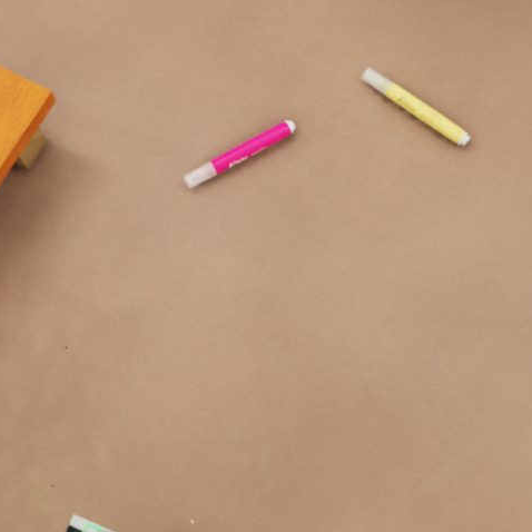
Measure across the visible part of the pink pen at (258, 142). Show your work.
Physical size: about 9.9 cm
Opposite edges: (214, 167), (293, 124)
Size in pixels = sqrt((293 - 214)^2 + (167 - 124)^2) = 90 px
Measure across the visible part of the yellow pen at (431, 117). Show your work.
Physical size: about 10.1 cm
Opposite edges: (388, 88), (467, 141)
Size in pixels = sqrt((467 - 388)^2 + (141 - 88)^2) = 95 px
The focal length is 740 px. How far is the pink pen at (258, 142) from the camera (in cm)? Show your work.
Distance = focal length * physical size / size in pixels = 740 * 9.9 / 90 = 81.4 cm
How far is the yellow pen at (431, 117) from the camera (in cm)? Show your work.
Distance = focal length * physical size / size in pixels = 740 * 10.1 / 95 = 78.7 cm
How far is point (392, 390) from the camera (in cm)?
72.3
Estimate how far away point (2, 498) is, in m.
0.708
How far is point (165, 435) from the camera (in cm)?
72.0
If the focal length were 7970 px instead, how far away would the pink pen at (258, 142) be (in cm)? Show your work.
Distance = focal length * physical size / size in pixels = 7970 * 9.9 / 90 = 876.7 cm
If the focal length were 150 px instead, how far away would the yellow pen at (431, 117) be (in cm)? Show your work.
Distance = focal length * physical size / size in pixels = 150 * 10.1 / 95 = 15.9 cm
